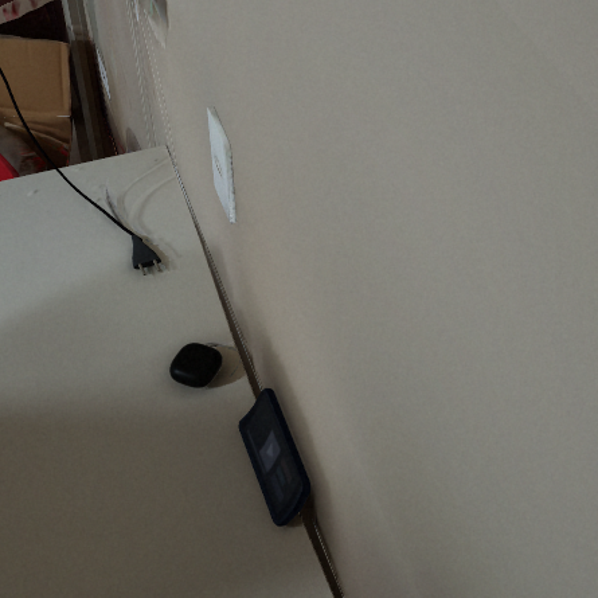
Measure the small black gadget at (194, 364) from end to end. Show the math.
True size ≈ 5.3 cm
Endpoints: (173, 357), (217, 372)
Size in pixels = sqrt((217 - 173)^2 + (372 - 357)^2) = 46 px
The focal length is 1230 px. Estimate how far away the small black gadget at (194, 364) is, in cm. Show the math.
Distance from the camera = focal length * true size / size in pixels = 1230 * 5.3 / 46 = 141.7 cm
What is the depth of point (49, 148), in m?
2.70
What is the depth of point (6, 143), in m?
2.54
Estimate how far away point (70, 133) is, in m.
2.57
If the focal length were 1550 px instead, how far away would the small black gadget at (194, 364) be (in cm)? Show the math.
Distance from the camera = focal length * true size / size in pixels = 1550 * 5.3 / 46 = 178.6 cm
